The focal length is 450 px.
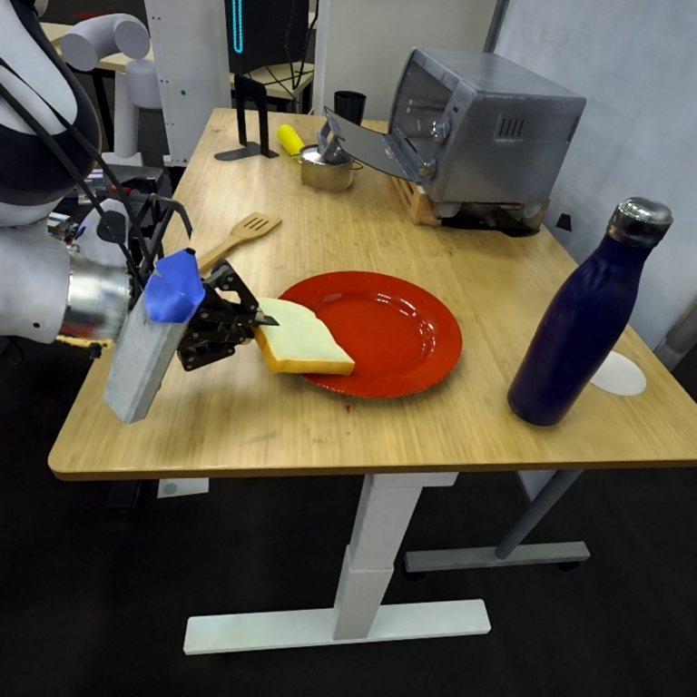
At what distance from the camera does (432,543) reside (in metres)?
1.268

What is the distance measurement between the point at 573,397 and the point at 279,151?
92.2cm

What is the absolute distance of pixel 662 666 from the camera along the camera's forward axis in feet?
3.609

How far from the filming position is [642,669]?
1091mm

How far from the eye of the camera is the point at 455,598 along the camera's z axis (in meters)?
1.165

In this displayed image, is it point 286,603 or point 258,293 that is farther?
point 286,603

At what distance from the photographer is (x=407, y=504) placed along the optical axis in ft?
2.073

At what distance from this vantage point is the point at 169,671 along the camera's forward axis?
987 millimetres

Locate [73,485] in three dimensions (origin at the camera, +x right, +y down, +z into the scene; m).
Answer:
(-0.783, 0.389, 1.279)

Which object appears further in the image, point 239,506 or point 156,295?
point 239,506

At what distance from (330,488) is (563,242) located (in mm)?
920

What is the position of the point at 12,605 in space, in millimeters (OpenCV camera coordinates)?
(-783, 599, 1045)

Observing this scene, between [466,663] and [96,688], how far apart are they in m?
0.818

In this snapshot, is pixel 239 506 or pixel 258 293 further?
pixel 239 506

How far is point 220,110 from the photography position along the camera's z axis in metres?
1.297

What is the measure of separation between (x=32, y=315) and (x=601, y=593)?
1447mm

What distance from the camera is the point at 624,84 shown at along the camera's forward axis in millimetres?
804
